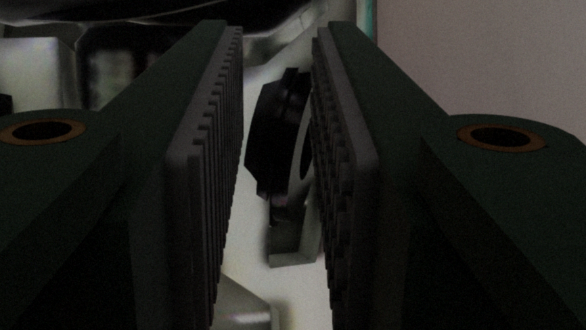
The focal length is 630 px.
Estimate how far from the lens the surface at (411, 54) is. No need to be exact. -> The distance between the lens and the surface at (411, 54) is 0.18 meters.
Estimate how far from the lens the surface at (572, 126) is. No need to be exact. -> The distance between the lens and the surface at (572, 126) is 0.19 meters.
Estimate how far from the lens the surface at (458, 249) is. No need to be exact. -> The distance between the lens and the surface at (458, 249) is 0.04 meters.
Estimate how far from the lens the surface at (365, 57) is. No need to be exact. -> The distance between the lens and the surface at (365, 57) is 0.09 meters.
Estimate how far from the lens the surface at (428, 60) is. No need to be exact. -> The distance between the lens and the surface at (428, 60) is 0.18 meters.
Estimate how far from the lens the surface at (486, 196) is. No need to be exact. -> The distance between the lens and the surface at (486, 196) is 0.04 meters.
